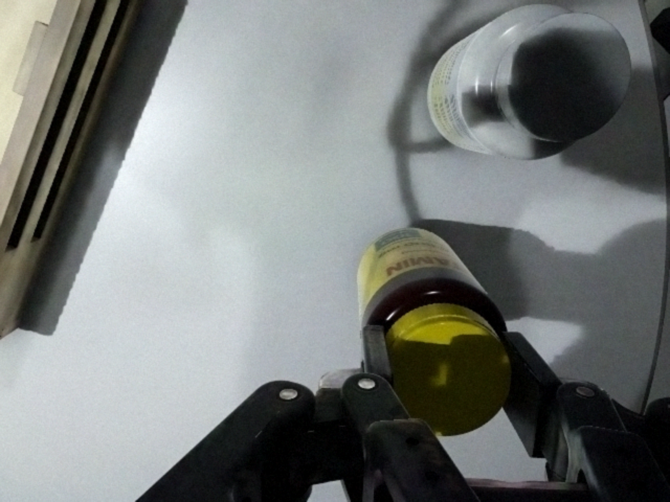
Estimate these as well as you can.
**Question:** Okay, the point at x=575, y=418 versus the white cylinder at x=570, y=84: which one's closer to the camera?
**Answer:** It looks like the point at x=575, y=418 is nearer.

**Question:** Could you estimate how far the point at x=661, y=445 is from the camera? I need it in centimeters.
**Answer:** About 11cm.

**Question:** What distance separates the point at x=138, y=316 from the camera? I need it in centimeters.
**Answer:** It's about 30cm away.

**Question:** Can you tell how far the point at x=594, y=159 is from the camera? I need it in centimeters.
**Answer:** 27cm.

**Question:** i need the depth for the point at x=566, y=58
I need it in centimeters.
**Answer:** I'd estimate 16cm.

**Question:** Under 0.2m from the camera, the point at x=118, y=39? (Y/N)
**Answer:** N

